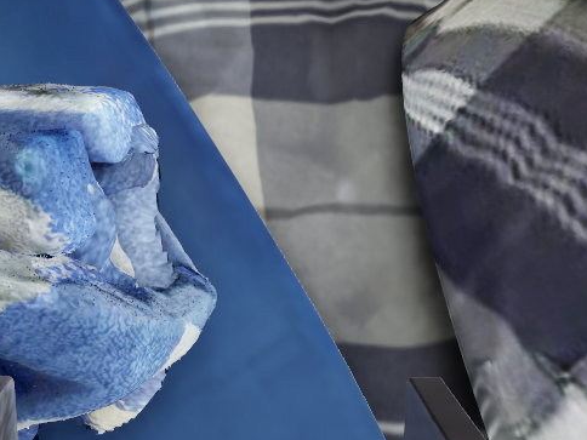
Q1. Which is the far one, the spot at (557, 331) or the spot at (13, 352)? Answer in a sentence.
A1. Between the spot at (557, 331) and the spot at (13, 352), the greater distance from the camera belongs to the spot at (557, 331).

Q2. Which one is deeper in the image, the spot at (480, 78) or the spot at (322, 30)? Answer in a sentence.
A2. Of the spot at (322, 30) and the spot at (480, 78), the one farther from the camera is the spot at (322, 30).

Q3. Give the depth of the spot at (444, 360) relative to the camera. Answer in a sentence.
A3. The distance from the camera to the spot at (444, 360) is 44.9 cm.

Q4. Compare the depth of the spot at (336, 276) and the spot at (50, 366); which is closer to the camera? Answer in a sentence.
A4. Checking the spot at (336, 276) against the spot at (50, 366), the one with less depth is the spot at (50, 366).

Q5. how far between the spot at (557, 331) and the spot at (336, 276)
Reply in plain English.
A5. Straight-line distance, the spot at (557, 331) to the spot at (336, 276): 13.0 cm.

